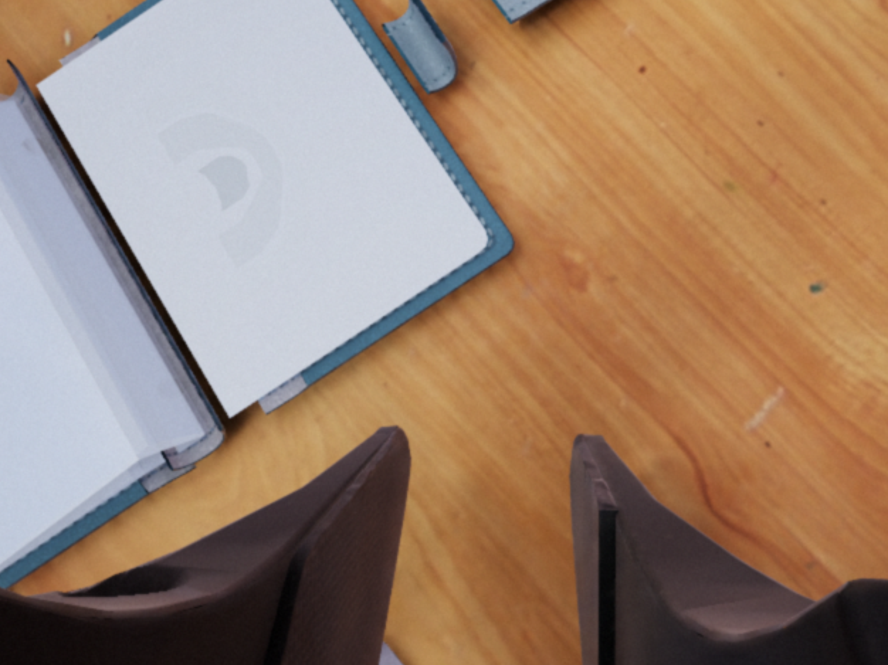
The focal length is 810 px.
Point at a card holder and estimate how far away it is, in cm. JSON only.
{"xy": [280, 248], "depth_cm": 18.5}
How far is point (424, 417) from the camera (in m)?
0.182
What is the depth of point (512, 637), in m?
0.174
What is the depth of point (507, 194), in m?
0.186
